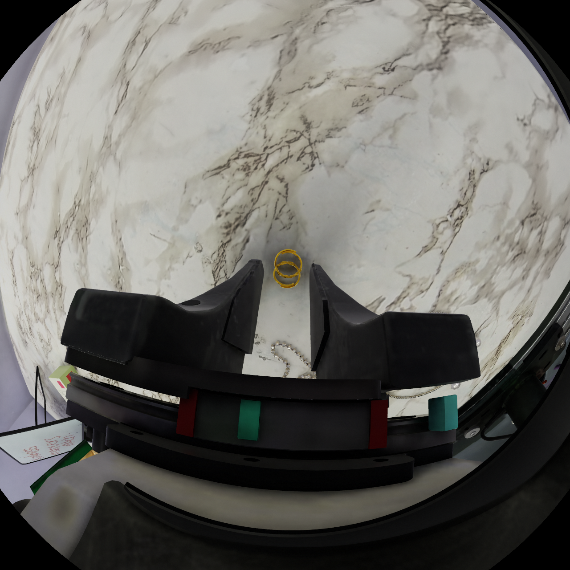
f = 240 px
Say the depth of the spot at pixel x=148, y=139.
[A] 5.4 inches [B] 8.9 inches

[A] 5.4 inches

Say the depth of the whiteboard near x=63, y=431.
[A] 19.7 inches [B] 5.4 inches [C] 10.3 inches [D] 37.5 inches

[C] 10.3 inches

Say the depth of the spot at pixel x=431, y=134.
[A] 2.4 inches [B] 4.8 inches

[B] 4.8 inches

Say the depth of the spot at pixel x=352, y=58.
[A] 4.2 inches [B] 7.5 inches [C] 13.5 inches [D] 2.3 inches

[A] 4.2 inches

